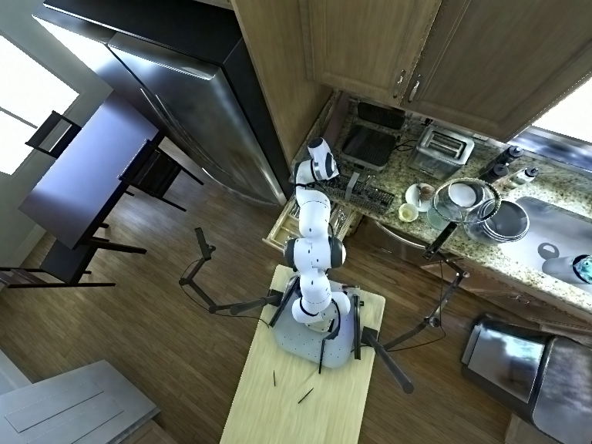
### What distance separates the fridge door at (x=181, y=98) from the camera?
0.83 meters

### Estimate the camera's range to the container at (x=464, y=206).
1.11 meters

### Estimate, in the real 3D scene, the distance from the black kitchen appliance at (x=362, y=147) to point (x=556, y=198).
1.10 meters

